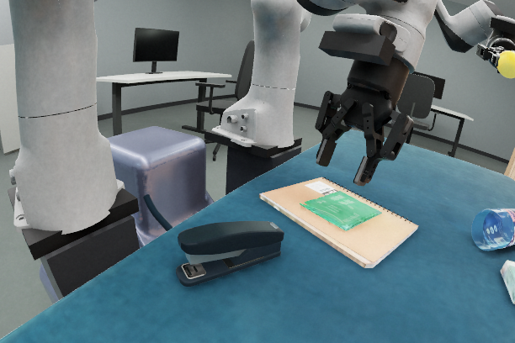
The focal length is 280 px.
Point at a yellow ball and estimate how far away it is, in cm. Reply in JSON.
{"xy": [512, 60], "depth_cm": 35.4}
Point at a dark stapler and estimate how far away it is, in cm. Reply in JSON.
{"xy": [222, 241], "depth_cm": 25.7}
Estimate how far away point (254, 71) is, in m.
0.619
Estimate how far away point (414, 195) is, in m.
0.556
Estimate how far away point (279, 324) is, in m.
0.232
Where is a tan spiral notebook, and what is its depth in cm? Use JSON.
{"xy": [372, 233], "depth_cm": 38.5}
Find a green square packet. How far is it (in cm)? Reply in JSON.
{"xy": [345, 218], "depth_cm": 40.4}
